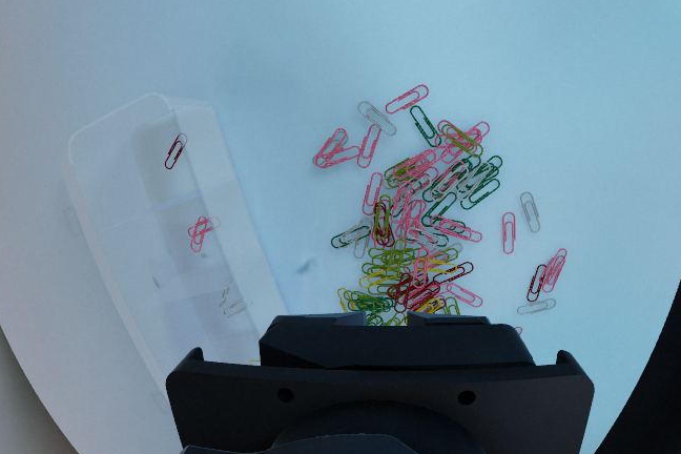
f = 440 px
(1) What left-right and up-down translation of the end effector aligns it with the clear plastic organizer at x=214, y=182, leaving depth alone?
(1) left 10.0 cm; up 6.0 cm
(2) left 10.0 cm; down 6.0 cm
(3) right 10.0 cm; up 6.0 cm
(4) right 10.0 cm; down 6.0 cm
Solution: 1
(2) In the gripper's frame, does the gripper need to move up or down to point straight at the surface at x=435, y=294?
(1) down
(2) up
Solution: 1
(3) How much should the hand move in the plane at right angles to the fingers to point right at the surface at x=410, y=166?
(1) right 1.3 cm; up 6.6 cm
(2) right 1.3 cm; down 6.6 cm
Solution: 1
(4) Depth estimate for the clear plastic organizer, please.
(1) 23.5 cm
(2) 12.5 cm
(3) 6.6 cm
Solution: 1
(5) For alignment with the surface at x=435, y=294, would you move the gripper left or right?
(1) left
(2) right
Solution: 2
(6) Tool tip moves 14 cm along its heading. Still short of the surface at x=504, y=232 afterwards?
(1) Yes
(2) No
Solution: 2
